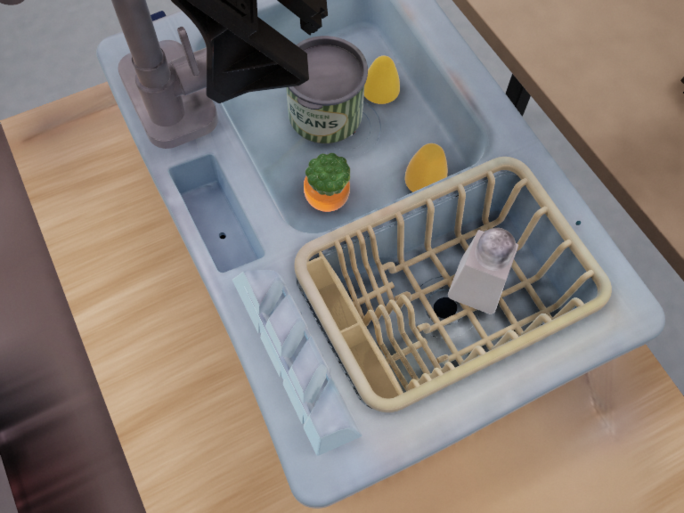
What distance is there between the yellow dish rack at 336,321 and the grey faucet spout at 130,13? Give it in cm. Number only.
24.0
What distance is there between the grey faucet knob at 196,62 and the surface at 482,183? Give it in cm. Number only.
21.8
What distance is there between the carrot at 326,170 and the light grey container at 500,249? Give it in cm. Number only.
15.0
